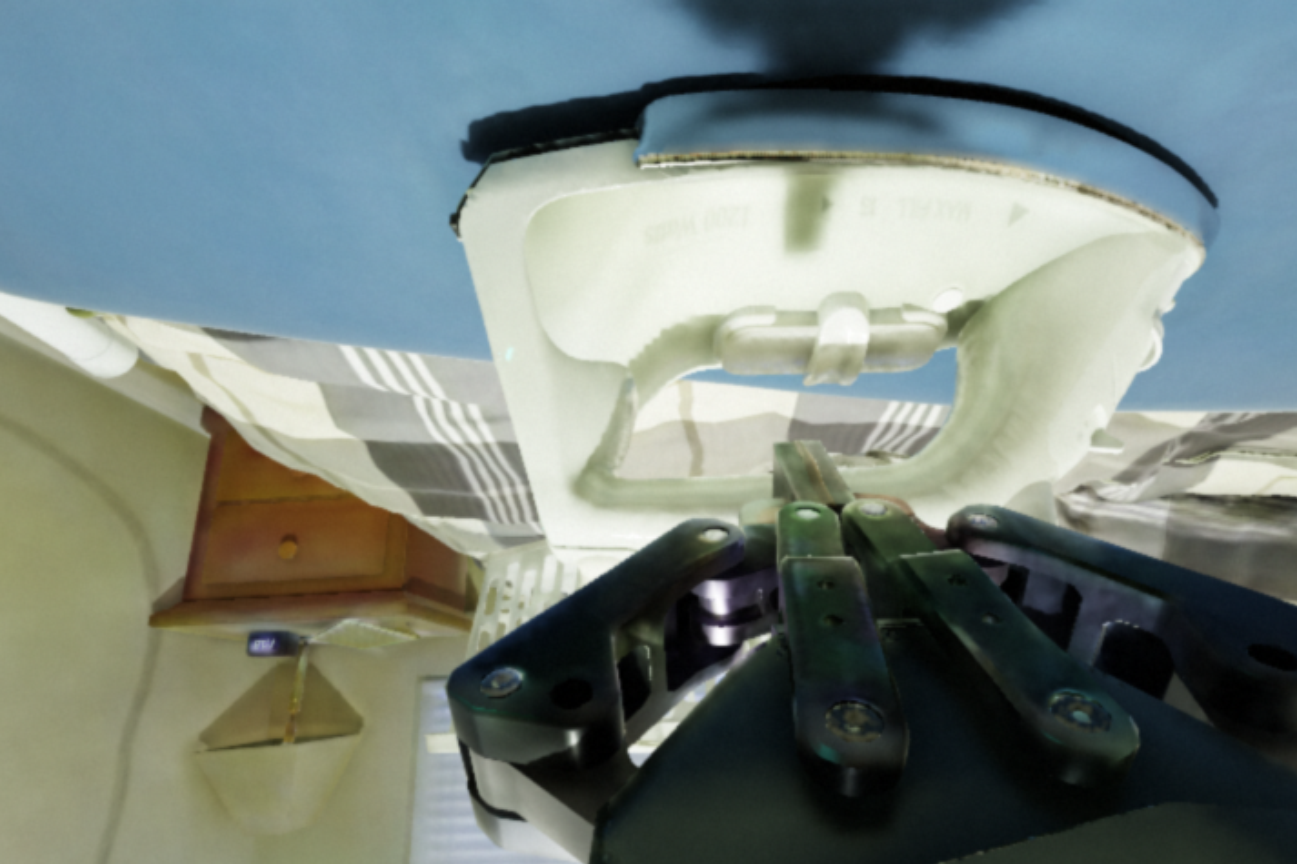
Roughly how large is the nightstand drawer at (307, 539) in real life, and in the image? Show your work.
True span ≈ 47.9 cm
Endpoints: (207, 545), (387, 535)
Span in the image = √((387 − 207)² + (545 − 535)²) = 180 px
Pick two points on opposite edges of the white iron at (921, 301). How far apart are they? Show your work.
True span ≈ 21.2 cm
Endpoints: (487, 338), (1182, 280)
Span in the image = √((1182 − 487)² + (338 − 280)²) = 697 px
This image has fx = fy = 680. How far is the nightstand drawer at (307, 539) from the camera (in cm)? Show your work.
Depth = focal length × true span / span in the image = 680 × 47.9 / 180 = 181.0 cm
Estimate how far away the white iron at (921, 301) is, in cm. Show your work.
Depth = focal length × true span / span in the image = 680 × 21.2 / 697 = 20.7 cm
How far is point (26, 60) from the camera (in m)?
0.17
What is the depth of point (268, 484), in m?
1.77
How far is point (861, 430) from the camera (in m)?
0.50
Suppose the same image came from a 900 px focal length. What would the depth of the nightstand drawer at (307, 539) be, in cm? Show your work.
Depth = focal length × true span / span in the image = 900 × 47.9 / 180 = 239.5 cm
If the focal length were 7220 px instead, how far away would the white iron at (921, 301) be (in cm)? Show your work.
Depth = focal length × true span / span in the image = 7220 × 21.2 / 697 = 219.6 cm
